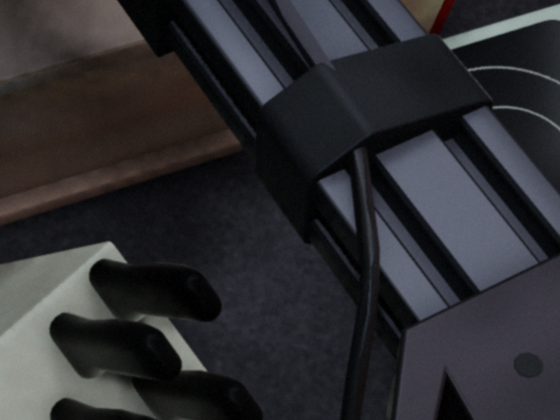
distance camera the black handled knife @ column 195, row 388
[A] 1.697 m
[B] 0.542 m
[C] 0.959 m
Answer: B
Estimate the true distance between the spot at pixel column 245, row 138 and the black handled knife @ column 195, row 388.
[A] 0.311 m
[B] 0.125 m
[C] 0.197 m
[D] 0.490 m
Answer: C
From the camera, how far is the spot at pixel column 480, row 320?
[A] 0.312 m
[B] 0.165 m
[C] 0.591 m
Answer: A
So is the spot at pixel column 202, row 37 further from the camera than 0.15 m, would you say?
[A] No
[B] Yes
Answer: B
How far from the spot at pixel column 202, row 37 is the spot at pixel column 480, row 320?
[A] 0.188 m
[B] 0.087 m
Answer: B
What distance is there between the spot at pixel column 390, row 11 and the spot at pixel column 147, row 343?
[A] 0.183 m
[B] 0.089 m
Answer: A
